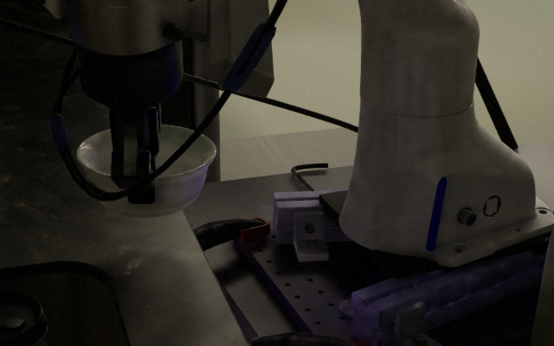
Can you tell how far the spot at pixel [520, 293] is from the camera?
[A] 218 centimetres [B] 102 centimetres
[B] 102 centimetres
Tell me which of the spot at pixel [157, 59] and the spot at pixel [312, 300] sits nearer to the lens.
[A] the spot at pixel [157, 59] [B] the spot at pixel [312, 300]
[A] the spot at pixel [157, 59]
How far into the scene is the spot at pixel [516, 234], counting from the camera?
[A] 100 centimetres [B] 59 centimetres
[A] 100 centimetres
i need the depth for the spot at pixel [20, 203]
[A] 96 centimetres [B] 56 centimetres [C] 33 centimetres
[A] 96 centimetres
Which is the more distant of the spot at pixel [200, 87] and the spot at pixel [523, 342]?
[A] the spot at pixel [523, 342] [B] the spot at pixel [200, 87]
[B] the spot at pixel [200, 87]
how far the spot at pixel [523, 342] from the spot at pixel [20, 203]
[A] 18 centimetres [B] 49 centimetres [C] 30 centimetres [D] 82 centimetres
[B] 49 centimetres
